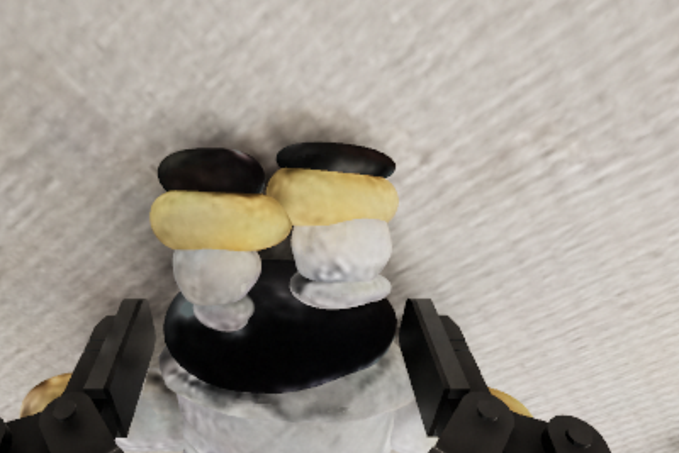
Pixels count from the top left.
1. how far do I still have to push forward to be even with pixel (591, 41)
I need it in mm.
I'd say 27 mm.
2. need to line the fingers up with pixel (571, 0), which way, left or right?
Right, that's it.
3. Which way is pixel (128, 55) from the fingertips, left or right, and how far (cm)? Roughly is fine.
Roughly 4 cm left for pixel (128, 55).
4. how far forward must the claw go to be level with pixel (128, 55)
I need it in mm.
Looks like 26 mm.
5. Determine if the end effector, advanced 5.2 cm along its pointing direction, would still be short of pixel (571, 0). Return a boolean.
False
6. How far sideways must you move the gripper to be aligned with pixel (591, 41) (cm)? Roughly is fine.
9 cm right, roughly.
